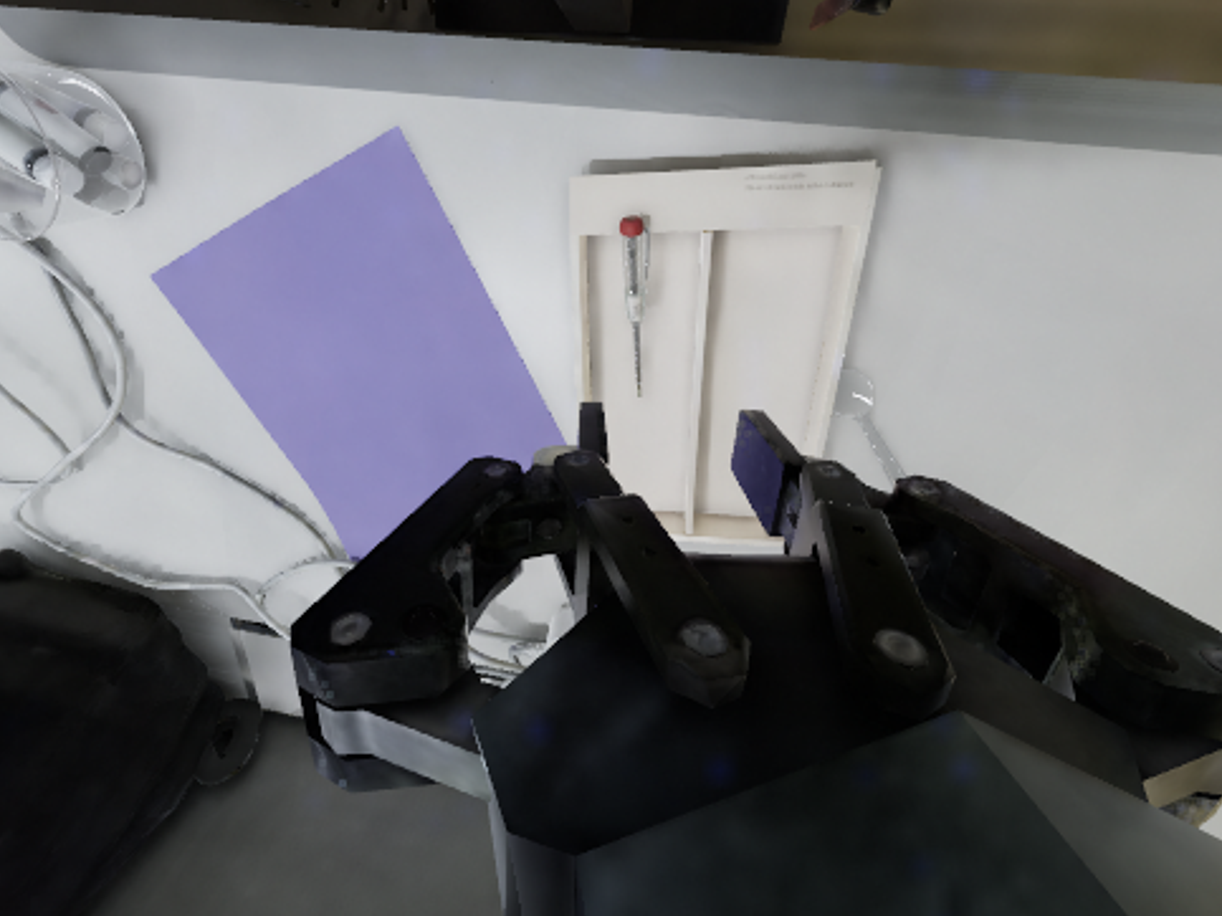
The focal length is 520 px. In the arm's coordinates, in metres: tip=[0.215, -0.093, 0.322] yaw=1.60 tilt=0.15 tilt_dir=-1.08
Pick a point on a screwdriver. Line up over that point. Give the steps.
Screwdriver: pixel (631, 234)
Spot straight below the gripper: (660, 277)
Error right in the picture ≈ -0.022 m
Error up in the picture ≈ 0.034 m
Picture right, in the arm's axes = (cos(yaw), sin(yaw)) = (cos(1.60), sin(1.60)) = (-0.029, 1.000)
Picture up, in the arm's axes = (-sin(yaw), cos(yaw)) = (-1.000, -0.029)
Move = error right × picture right + error up × picture up = -0.022 × (-0.029, 1.000) + 0.034 × (-1.000, -0.029) = (-0.033, -0.023) m
Goal = tip + move = (0.215, -0.093) + (-0.033, -0.023) = (0.182, -0.116) m
Distance to move = √((-0.033)² + (-0.023)²) = 0.040 m
Lined up already (within 0.02 m)? 0.040 ≥ 0.02, so no
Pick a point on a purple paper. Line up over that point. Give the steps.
Purple paper: pixel (309, 345)
Spot straight below the gripper: (660, 277)
Error right in the picture ≈ -0.282 m
Error up in the picture ≈ -0.076 m
Picture right, in the arm's axes = (cos(yaw), sin(yaw)) = (cos(1.60), sin(1.60)) = (-0.029, 1.000)
Picture up, in the arm's axes = (-sin(yaw), cos(yaw)) = (-1.000, -0.029)
Move = error right × picture right + error up × picture up = -0.282 × (-0.029, 1.000) + (-0.076) × (-1.000, -0.029) = (0.084, -0.280) m
Goal = tip + move = (0.215, -0.093) + (0.084, -0.280) = (0.299, -0.373) m
Distance to move = √(0.084² + (-0.280)²) = 0.292 m
Lined up already (within 0.02 m)? 0.292 ≥ 0.02, so no
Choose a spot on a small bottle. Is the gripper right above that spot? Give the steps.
Small bottle: pixel (31, 153)
Spot straight below the gripper: (660, 277)
Error right in the picture ≈ -0.407 m
Error up in the picture ≈ 0.066 m
Picture right, in the arm's axes = (cos(yaw), sin(yaw)) = (cos(1.60), sin(1.60)) = (-0.029, 1.000)
Picture up, in the arm's axes = (-sin(yaw), cos(yaw)) = (-1.000, -0.029)
Move = error right × picture right + error up × picture up = -0.407 × (-0.029, 1.000) + 0.066 × (-1.000, -0.029) = (-0.054, -0.409) m
Goal = tip + move = (0.215, -0.093) + (-0.054, -0.409) = (0.161, -0.502) m
Distance to move = √((-0.054)² + (-0.409)²) = 0.413 m
Lined up (within 0.02 m)? 0.413 ≥ 0.02, so no
